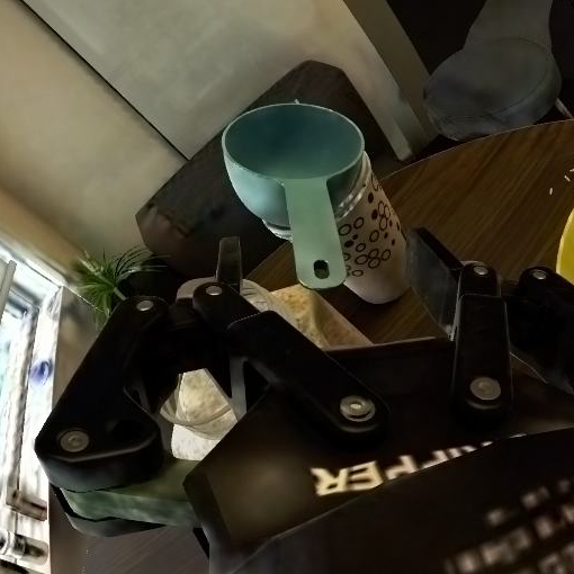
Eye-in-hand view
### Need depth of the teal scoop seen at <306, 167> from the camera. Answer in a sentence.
Measured from the camera, the teal scoop seen at <306, 167> is 32.2 cm away.

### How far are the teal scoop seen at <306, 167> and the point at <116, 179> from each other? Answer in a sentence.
The Euclidean distance from the teal scoop seen at <306, 167> to the point at <116, 179> measures 151.6 cm.

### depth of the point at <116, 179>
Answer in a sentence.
From where the picture was taken, the point at <116, 179> is about 163.4 cm away.

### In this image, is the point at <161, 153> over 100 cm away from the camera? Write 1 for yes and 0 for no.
1

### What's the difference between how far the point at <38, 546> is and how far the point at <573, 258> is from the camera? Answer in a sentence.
The depth of the point at <38, 546> minus the depth of the point at <573, 258> comes out to 48.1 cm.

